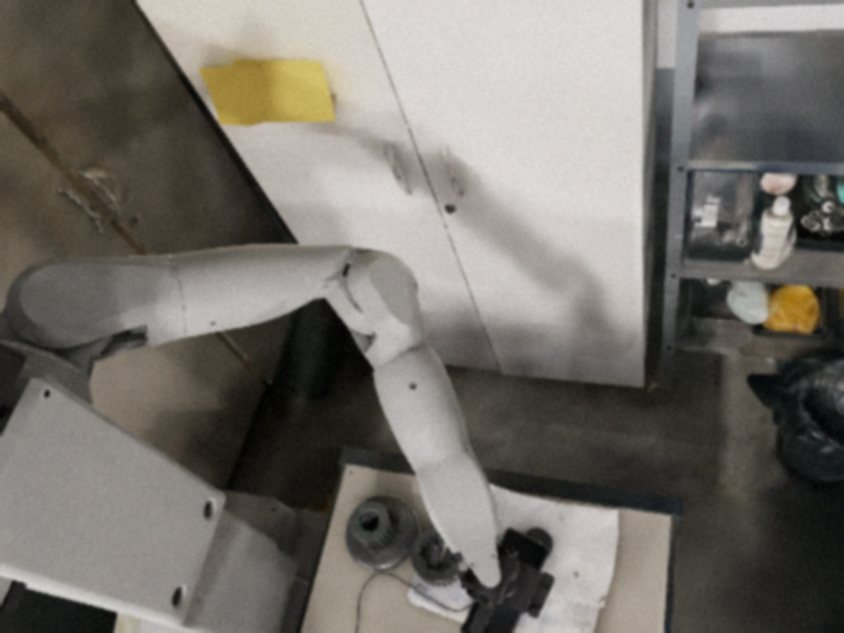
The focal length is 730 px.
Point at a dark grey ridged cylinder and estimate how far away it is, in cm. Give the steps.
Pixel: (394, 526)
Endpoints: (383, 494), (383, 572)
Apparent span = 572 - 494 = 78 px
Real span ≈ 13.2 cm
Distance = focal length * real span / apparent span = 730 * 13.2 / 78 = 123.5 cm
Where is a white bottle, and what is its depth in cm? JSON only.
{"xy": [778, 221], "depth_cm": 141.0}
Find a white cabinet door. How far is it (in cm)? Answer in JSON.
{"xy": [546, 251], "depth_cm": 153.4}
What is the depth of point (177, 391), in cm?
189.3
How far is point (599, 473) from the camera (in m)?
2.000
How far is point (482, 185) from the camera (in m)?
1.392
